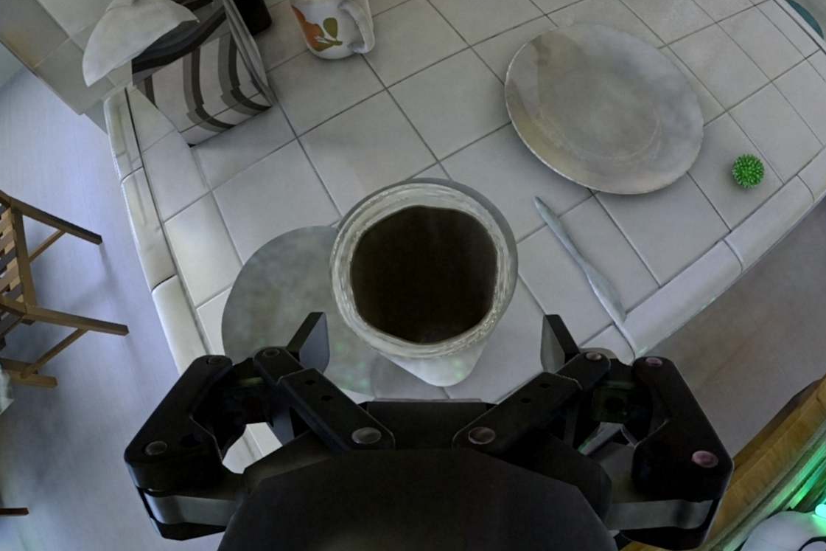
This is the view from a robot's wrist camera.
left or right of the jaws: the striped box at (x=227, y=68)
left
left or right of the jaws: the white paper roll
left
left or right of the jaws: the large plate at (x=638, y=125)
right
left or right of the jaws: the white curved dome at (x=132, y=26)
left
